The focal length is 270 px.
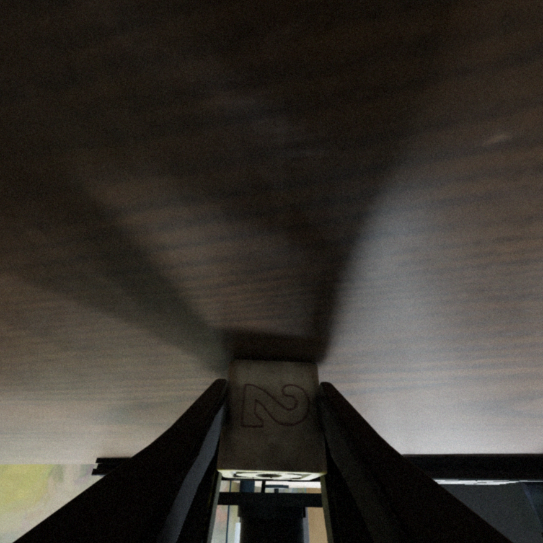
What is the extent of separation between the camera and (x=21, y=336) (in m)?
0.081

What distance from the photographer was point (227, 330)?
0.076 meters

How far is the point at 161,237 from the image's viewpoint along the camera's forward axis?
0.050 meters

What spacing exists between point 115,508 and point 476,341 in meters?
0.091

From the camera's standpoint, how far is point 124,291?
6.2cm

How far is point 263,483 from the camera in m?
0.353

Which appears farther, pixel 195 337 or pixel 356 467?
pixel 195 337

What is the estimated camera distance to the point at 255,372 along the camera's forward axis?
0.086 metres

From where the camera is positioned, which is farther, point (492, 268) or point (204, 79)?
point (492, 268)

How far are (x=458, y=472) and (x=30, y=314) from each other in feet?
1.081

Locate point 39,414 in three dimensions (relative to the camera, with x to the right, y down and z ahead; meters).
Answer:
(-0.135, 0.084, 0.155)

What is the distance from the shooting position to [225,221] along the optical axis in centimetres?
4.7

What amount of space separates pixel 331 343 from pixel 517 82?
0.066m

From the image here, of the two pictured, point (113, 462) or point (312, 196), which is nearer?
point (312, 196)

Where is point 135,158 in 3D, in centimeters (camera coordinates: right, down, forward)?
(-1.9, -1.6, 3.8)

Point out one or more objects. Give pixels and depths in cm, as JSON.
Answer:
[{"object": "cube", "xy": [278, 446], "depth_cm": 7.3}]

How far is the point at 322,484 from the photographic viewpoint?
7.4 cm

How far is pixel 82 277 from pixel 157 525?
0.156 ft
